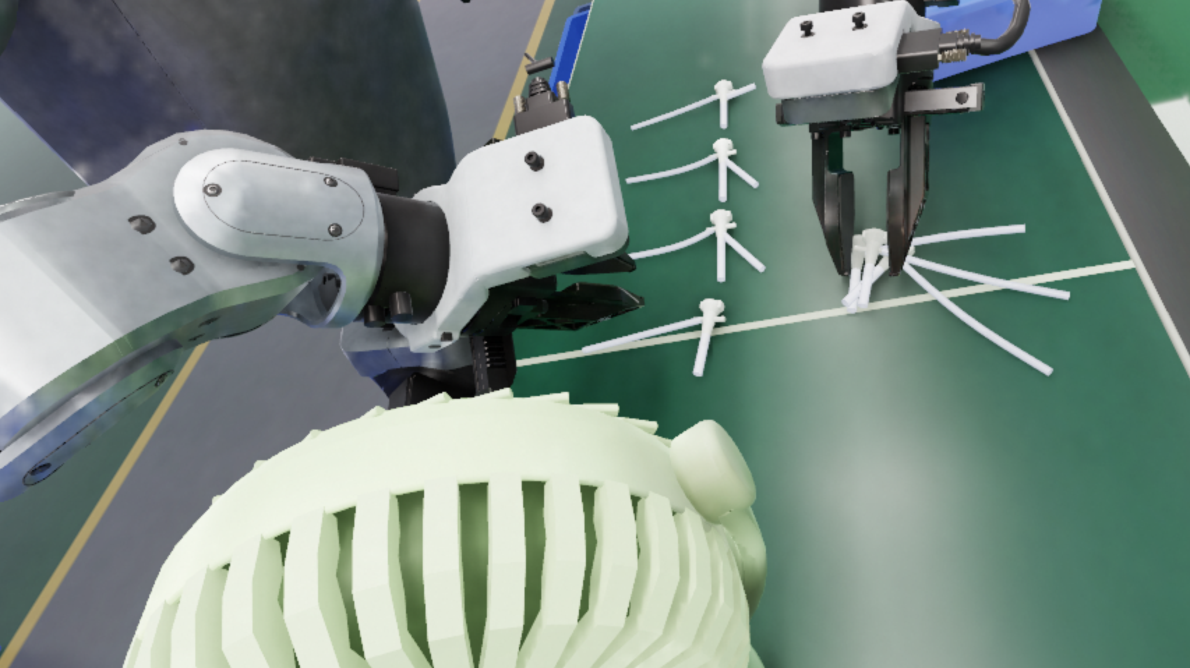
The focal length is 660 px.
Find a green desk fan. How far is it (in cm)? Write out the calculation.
Location: (515, 552)
Edge pixels: (132, 639), (748, 637)
Span in the image = √((748 - 132)² + (639 - 637)²) = 616 px
True span ≈ 11.4 cm
Depth = focal length · true span / span in the image = 660 · 11.4 / 616 = 12.2 cm
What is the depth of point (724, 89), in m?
0.500
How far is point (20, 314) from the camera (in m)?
0.152
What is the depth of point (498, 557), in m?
0.113
